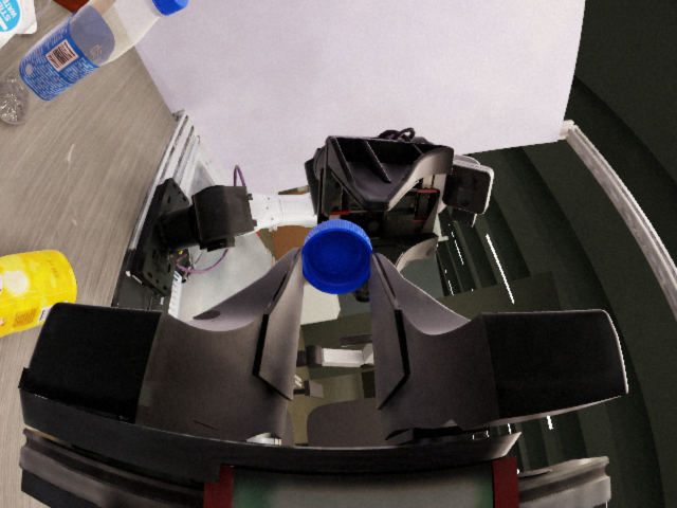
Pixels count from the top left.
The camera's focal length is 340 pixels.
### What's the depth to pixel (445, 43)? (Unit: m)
0.569

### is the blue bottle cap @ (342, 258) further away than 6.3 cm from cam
yes

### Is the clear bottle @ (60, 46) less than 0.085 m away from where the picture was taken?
no

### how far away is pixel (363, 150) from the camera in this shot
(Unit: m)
0.225

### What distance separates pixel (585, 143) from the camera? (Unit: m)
0.727

